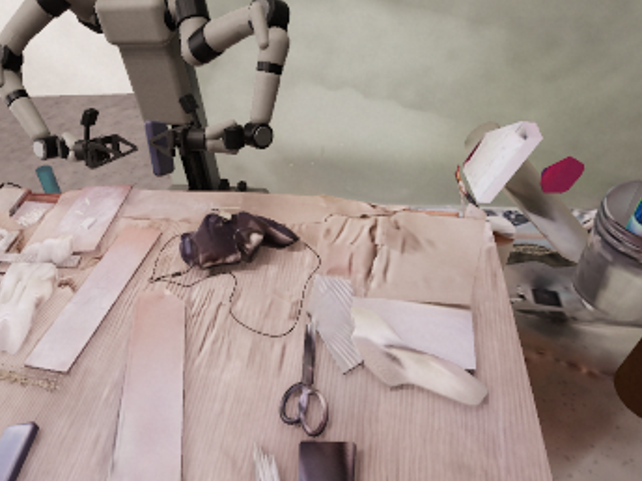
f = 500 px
### Determine whether the long pinkish board @ (x=112, y=280) is positioned at a distance of less than 700 mm from the camera.
Nope.

### I want the one farther from the camera, pixel (x=28, y=12) or pixel (x=174, y=343).
pixel (x=28, y=12)

### Which is farther from the spot the photo was taken from, pixel (x=523, y=474) or pixel (x=415, y=325)?
pixel (x=415, y=325)

### Distance, the long pinkish board @ (x=112, y=280) to pixel (x=415, y=325), in mm? Digits only.
720

